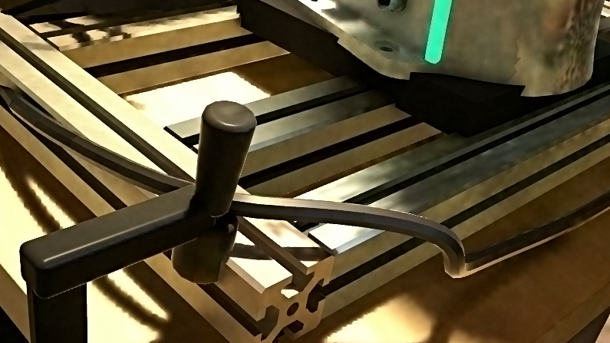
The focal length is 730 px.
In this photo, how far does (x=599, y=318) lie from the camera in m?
0.500

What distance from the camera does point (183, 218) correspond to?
0.264 metres

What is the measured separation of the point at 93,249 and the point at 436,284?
0.181 m

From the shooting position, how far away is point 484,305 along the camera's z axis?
13.78 inches

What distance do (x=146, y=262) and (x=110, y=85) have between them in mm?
169

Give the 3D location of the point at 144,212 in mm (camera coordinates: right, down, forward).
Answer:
(-57, 15, 259)

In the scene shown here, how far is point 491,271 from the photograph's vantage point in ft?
1.228

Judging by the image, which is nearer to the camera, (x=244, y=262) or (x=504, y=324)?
(x=244, y=262)

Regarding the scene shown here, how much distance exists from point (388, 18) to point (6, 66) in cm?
22.2

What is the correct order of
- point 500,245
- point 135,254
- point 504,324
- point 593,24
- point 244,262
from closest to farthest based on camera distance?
1. point 135,254
2. point 244,262
3. point 504,324
4. point 500,245
5. point 593,24

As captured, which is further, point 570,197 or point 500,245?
point 570,197

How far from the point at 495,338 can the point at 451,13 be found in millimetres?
178

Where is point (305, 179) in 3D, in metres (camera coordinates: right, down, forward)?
(0.000, 0.005, 0.405)

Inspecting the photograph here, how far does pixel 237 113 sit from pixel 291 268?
0.076 meters

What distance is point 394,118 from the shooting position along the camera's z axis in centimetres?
44.1

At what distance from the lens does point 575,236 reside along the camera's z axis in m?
0.414

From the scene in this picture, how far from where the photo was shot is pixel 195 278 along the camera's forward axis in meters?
0.287

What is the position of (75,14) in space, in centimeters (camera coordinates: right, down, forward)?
(-16.9, -11.6, 54.0)

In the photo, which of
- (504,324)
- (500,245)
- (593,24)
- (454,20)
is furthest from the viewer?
(593,24)

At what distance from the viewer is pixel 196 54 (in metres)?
0.504

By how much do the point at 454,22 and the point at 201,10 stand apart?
191 mm

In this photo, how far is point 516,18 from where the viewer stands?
0.409 metres

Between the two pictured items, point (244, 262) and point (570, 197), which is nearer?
point (244, 262)
